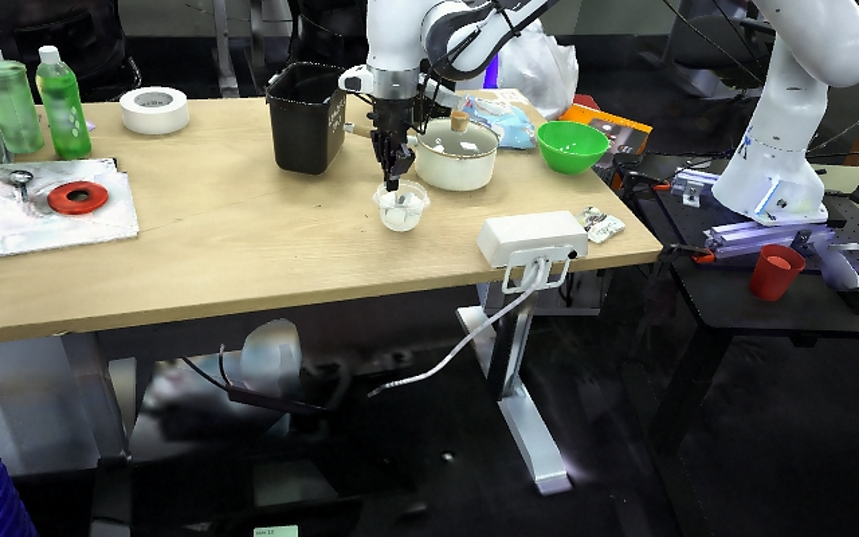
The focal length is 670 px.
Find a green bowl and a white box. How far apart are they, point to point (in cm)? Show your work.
Green bowl: pixel (568, 140), depth ≈ 151.6 cm
White box: pixel (506, 239), depth ≈ 113.6 cm
Difference across the image ≈ 30.3 cm
Depth difference = 151.6 - 113.6 = 38.0 cm
Total distance = sqrt(difference across the image^2 + depth difference^2) = sqrt(30.3^2 + 38.0^2) = 48.6 cm
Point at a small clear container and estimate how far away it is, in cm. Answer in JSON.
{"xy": [406, 215], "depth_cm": 116.3}
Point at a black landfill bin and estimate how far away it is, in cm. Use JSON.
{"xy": [291, 113], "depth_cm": 124.8}
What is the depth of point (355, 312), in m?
2.140
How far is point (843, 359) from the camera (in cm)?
218.7
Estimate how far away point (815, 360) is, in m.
2.168
